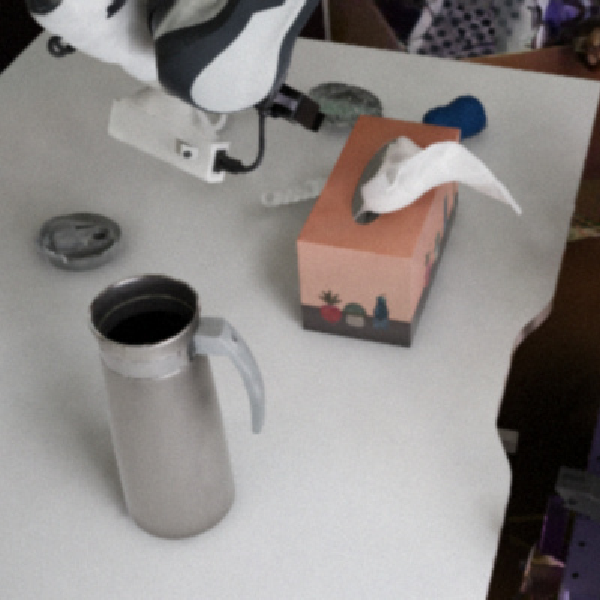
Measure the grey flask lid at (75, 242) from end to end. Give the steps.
Physical size ≈ 9.5 cm
Edge pixels: (34, 242), (121, 242)
Size in the image = 121 − 34 = 87 px
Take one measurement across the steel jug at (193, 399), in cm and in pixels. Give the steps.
Physical size ≈ 12.6 cm
Edge pixels: (108, 417), (263, 386)
Size in the image = √((263 − 108)² + (417 − 386)²) = 158 px
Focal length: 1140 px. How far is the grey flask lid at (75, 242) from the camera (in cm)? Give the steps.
Depth = focal length × physical size / size in the image = 1140 × 9.5 / 87 = 124.5 cm
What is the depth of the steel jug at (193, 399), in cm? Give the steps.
Depth = focal length × physical size / size in the image = 1140 × 12.6 / 158 = 90.9 cm
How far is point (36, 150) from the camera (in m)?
1.412
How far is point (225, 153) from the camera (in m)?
1.003
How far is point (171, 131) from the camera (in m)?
1.010
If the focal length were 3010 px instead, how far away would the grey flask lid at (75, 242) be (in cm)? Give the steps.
Depth = focal length × physical size / size in the image = 3010 × 9.5 / 87 = 328.7 cm
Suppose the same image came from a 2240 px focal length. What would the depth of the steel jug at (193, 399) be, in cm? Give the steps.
Depth = focal length × physical size / size in the image = 2240 × 12.6 / 158 = 178.6 cm
